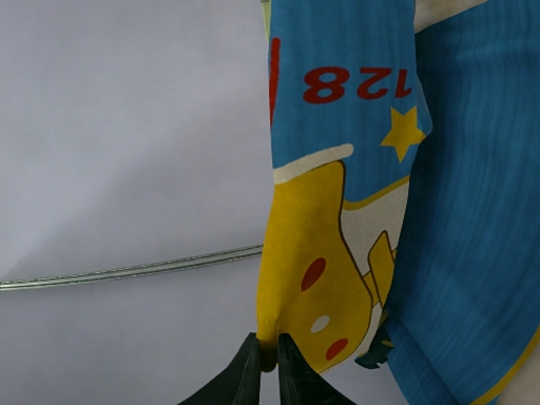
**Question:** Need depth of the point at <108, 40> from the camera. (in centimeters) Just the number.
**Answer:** 32.7

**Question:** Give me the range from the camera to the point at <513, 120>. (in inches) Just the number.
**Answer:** 3.7

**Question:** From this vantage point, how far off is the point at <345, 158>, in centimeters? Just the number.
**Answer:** 10.5

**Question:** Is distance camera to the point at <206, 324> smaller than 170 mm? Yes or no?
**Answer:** no

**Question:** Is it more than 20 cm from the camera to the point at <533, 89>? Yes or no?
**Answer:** no

